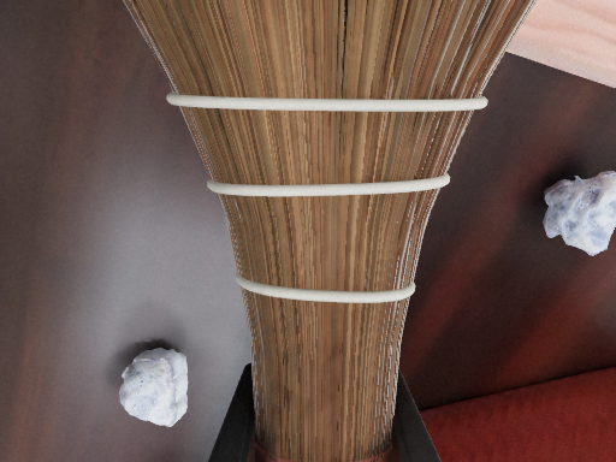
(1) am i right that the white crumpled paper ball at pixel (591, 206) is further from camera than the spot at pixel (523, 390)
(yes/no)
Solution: no
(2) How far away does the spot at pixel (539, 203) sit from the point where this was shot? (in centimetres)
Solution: about 33.1 centimetres
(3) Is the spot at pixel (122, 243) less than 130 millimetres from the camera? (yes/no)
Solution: no
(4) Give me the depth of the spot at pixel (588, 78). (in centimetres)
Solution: about 28.3 centimetres
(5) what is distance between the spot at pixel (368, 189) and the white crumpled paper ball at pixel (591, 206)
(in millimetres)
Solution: about 257 millimetres
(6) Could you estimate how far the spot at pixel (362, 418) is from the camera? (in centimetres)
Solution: about 8.7 centimetres
